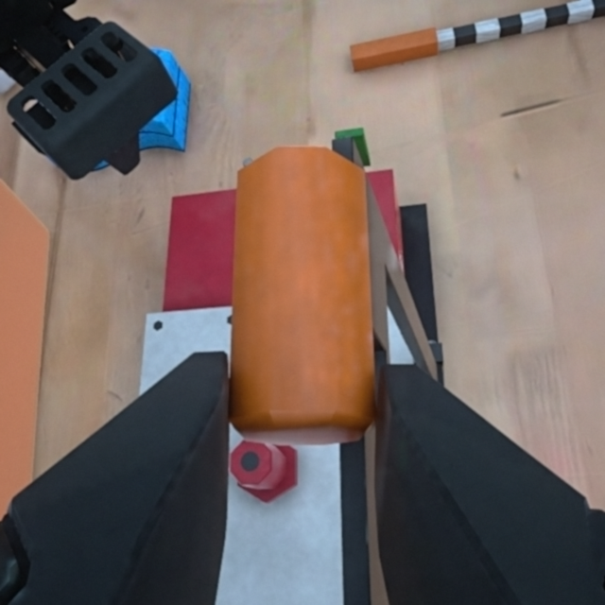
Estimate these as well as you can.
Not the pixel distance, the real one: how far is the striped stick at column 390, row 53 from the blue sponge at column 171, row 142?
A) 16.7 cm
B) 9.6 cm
A
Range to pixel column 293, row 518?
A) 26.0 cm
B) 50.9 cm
A
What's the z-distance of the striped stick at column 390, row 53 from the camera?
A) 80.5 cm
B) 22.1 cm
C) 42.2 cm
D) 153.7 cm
C
